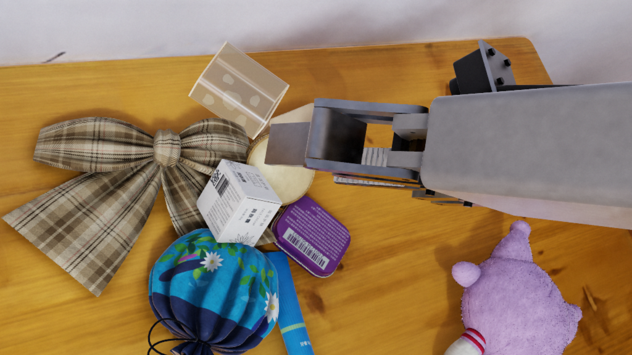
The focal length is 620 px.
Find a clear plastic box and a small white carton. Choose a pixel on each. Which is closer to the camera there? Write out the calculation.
Clear plastic box: pixel (224, 87), depth ≈ 44.5 cm
Small white carton: pixel (226, 208), depth ≈ 39.3 cm
Compare the depths: 39.3 < 44.5
Answer: small white carton
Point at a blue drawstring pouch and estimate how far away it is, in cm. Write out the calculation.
Location: (236, 285)
Opposite edges: (148, 291), (278, 291)
Apparent size = 278 − 148 = 130 px
Actual size ≈ 8.2 cm
Distance from the camera = focal length × actual size ÷ apparent size = 620 × 8.2 ÷ 130 = 39.1 cm
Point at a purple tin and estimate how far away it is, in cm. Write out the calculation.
Location: (316, 226)
Opposite edges: (280, 212), (340, 260)
Apparent size = √((340 − 280)² + (260 − 212)²) = 77 px
Actual size ≈ 5.6 cm
Distance from the camera = focal length × actual size ÷ apparent size = 620 × 5.6 ÷ 77 = 45.1 cm
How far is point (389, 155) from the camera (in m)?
0.28
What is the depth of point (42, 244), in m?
0.37
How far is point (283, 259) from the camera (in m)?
0.44
